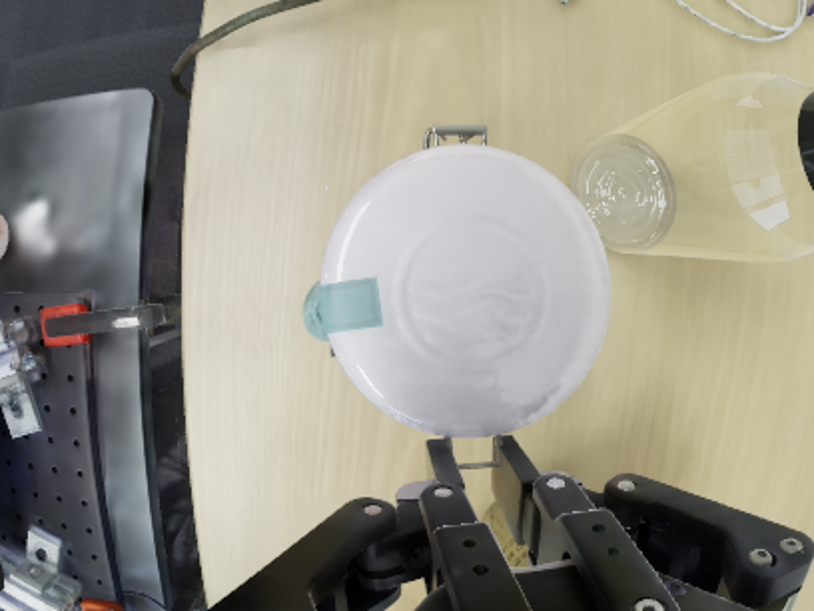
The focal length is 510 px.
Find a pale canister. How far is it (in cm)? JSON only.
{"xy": [419, 304], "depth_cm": 15.0}
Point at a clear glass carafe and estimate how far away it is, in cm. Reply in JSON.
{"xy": [755, 138], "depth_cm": 14.0}
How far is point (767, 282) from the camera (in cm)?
32.7
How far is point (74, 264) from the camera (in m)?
0.320
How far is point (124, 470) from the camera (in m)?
0.353
